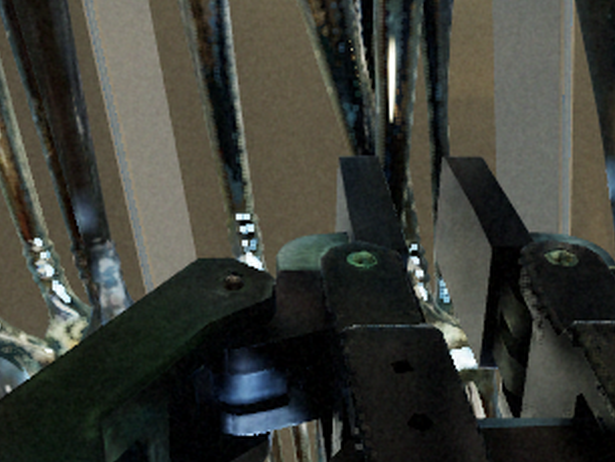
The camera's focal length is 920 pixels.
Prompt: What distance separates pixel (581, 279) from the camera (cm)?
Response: 12

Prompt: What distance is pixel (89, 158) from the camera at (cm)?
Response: 18

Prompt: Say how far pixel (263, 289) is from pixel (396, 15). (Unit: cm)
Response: 7

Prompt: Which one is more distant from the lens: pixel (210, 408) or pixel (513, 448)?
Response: pixel (210, 408)

